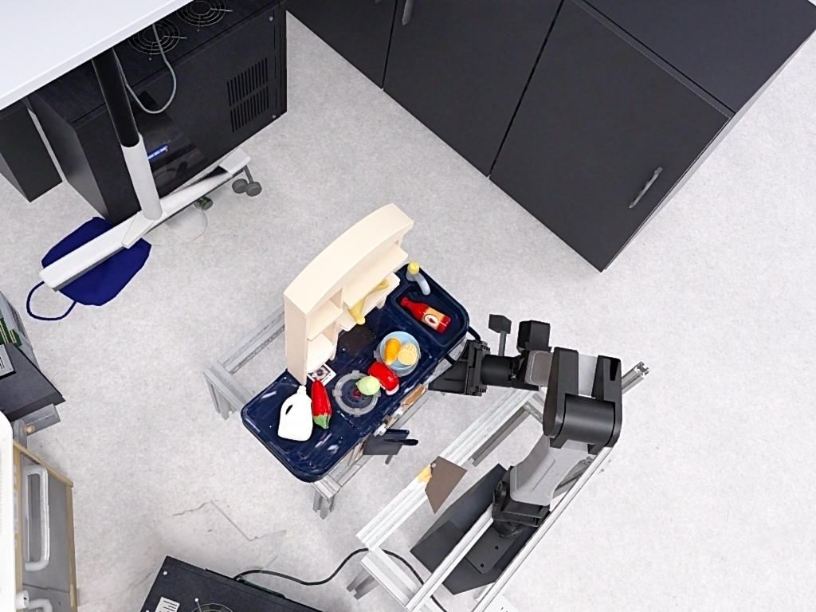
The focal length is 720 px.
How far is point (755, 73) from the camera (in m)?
1.505
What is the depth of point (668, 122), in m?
1.554
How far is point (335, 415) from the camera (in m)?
1.272
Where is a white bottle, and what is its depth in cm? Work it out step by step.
Location: (300, 417)
Edges: (294, 439), (300, 385)
Size in pixels = √((300 - 294)² + (439 - 385)²) = 54 px
True size ≈ 9.5 cm
Distance from the camera = focal length × true size / size in pixels = 720 × 9.5 / 54 = 126.7 cm
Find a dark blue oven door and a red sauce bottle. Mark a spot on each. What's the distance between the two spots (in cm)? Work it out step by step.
Dark blue oven door: pixel (386, 445), depth ≈ 139.7 cm
Red sauce bottle: pixel (423, 313), depth ≈ 137.5 cm
Gap across the image ≈ 26.5 cm
Depth gap = 139.7 - 137.5 = 2.2 cm
Total distance = √(gap across the image² + depth gap²) = √(26.5² + 2.2²) = 26.6 cm
